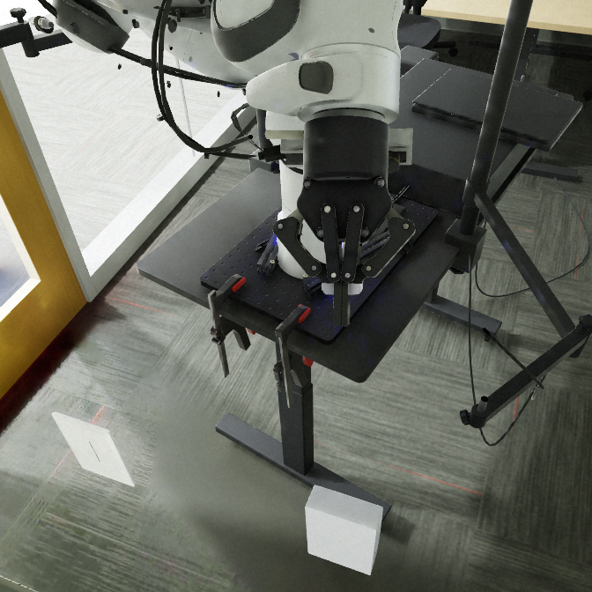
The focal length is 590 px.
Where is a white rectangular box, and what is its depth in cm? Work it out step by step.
Position in the image: (339, 534)
Edges: (305, 517), (378, 541)
Apparent size = √((378 − 305)² + (541 − 517)²) = 77 px
Physical size ≈ 8.1 cm
Depth = focal length × physical size ÷ apparent size = 590 × 8.1 ÷ 77 = 62.1 cm
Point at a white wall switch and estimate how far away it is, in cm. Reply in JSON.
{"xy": [88, 449], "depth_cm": 69.2}
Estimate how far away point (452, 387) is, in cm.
208.8
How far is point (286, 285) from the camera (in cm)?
113.8
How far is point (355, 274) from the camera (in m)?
0.52
